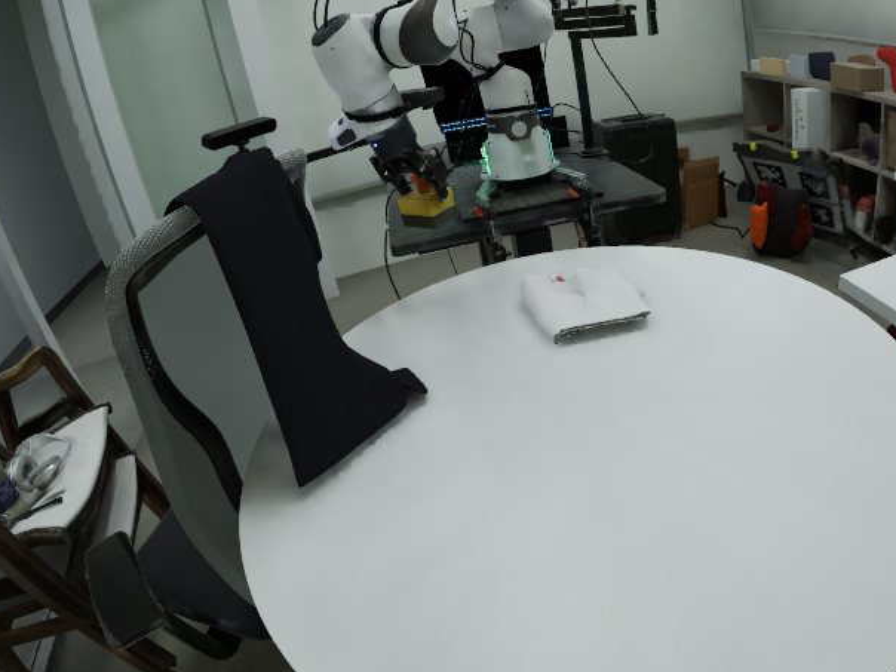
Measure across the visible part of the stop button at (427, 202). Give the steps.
Real size ~ 10.2 cm
Edge pixels: (397, 199), (456, 205)
Apparent size = sqrt((456 - 397)**2 + (205 - 199)**2) = 59 px
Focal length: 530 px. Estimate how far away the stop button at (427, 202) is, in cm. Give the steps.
Distance = focal length * real size / apparent size = 530 * 10.2 / 59 = 91.6 cm
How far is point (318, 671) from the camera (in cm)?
38.0
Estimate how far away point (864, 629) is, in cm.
27.9
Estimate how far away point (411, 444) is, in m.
0.622
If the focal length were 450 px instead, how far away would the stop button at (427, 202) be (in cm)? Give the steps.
Distance = focal length * real size / apparent size = 450 * 10.2 / 59 = 77.8 cm
